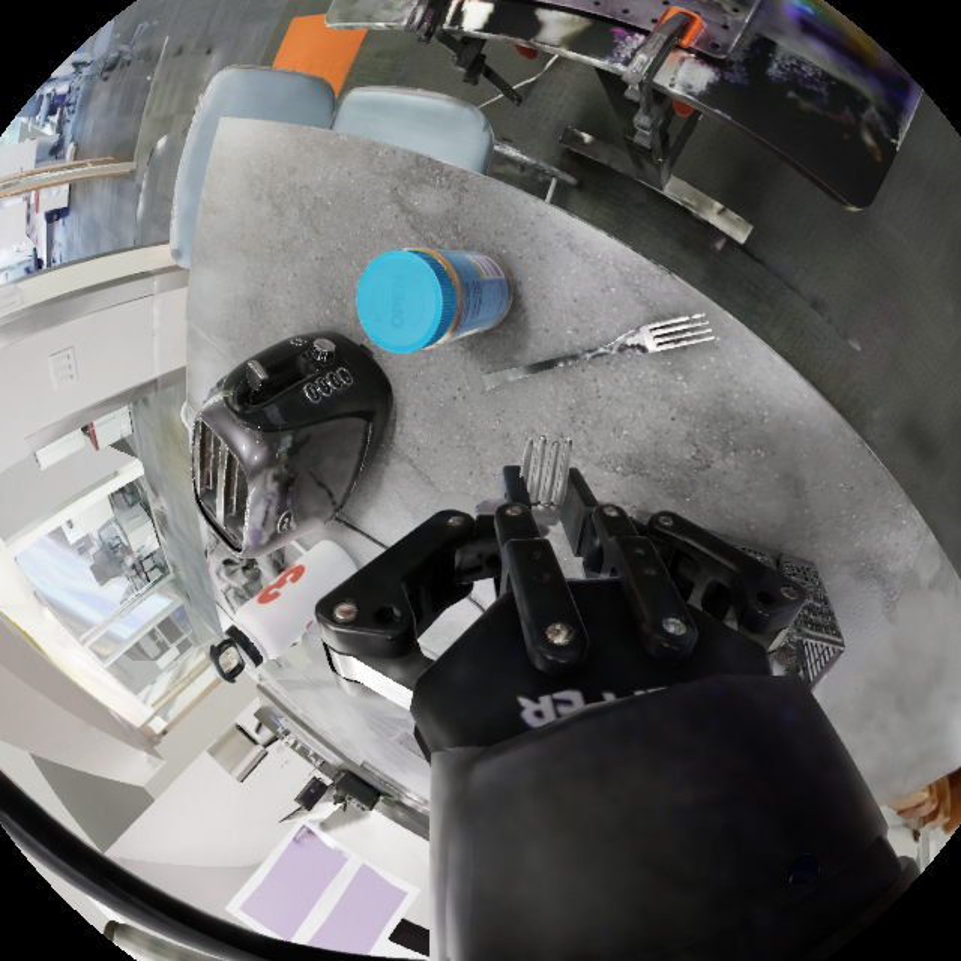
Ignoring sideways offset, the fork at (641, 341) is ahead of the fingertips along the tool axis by 0.16 m.
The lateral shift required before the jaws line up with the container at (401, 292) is 0.07 m to the left.
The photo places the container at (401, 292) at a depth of 0.25 m.
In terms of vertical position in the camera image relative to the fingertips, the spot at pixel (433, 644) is further down.
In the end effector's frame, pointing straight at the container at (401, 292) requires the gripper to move up.
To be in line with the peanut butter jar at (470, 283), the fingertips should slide 0.03 m to the left.
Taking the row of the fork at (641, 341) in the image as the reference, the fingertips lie below it.
